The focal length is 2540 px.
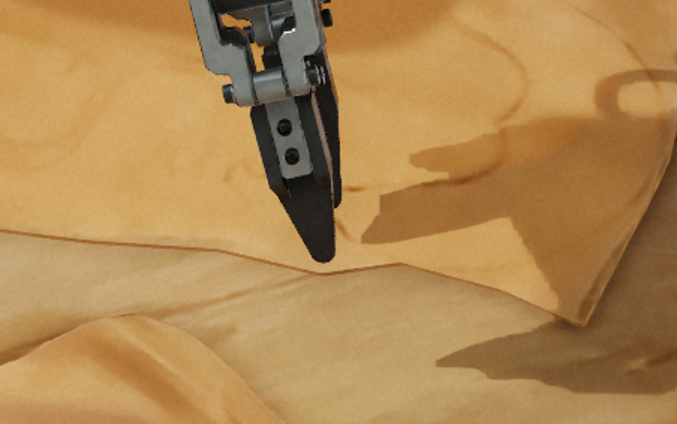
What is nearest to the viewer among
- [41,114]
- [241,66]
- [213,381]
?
[241,66]

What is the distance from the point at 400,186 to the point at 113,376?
13.6 centimetres

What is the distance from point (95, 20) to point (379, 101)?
0.112m

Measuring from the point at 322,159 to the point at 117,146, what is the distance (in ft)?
0.419

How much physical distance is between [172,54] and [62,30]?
0.043 m

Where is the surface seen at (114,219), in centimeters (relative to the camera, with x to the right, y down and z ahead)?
(-7.9, 0.3, 89.4)

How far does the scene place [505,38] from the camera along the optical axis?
3.124ft

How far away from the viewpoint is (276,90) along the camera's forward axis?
791mm

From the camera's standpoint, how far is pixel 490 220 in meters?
0.899

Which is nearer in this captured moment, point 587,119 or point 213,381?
point 213,381

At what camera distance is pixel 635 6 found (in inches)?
37.97

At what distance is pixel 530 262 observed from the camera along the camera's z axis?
34.95 inches

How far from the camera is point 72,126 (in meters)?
0.919

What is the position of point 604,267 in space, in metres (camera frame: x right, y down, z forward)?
(0.093, 0.019, 0.887)

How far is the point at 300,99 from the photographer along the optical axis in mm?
807

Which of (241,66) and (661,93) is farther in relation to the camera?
(661,93)

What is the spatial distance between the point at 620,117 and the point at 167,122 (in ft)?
0.542

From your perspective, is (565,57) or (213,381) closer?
(213,381)

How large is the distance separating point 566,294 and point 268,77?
15.1 centimetres

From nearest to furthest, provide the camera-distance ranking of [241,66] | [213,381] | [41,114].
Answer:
1. [241,66]
2. [213,381]
3. [41,114]

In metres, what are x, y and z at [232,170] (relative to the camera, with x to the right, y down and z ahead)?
(-0.038, -0.015, 0.909)

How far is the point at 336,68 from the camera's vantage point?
941 mm

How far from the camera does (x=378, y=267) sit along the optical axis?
0.885 metres
